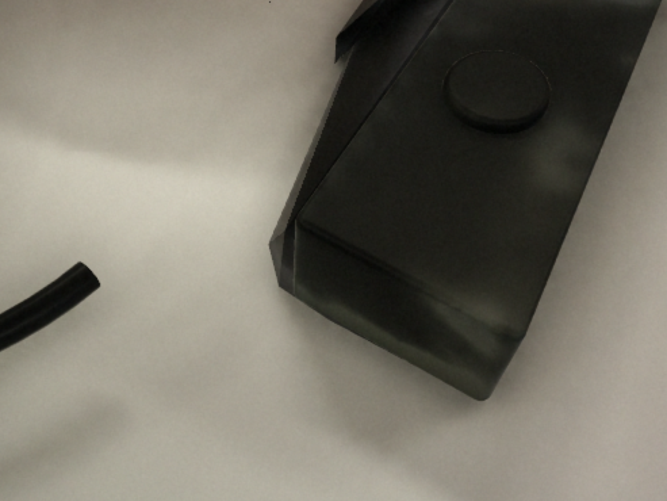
Query: Compute the depth of the black elongated block seen at (433, 156) in camera coordinates. A rough figure will do. Reply in plain English.
Result: Estimated at 15 cm.
Query: How far does the surface at (662, 477) lie from the point of view of this shot? A rough figure will do. Reply in plain English.
Result: 14 cm from the camera.
Query: For this image, determine the depth of the surface at (34, 180). A rough figure will do. Reply in plain English.
Result: It's roughly 17 cm from the lens.
Query: Depth reading at the surface at (53, 197)? A rough figure will do. Reply in plain English.
Result: Approximately 17 cm.
Query: closer one? the surface at (440, 486) / the surface at (610, 267)
Reply in plain English.
Result: Looks like the surface at (440, 486).
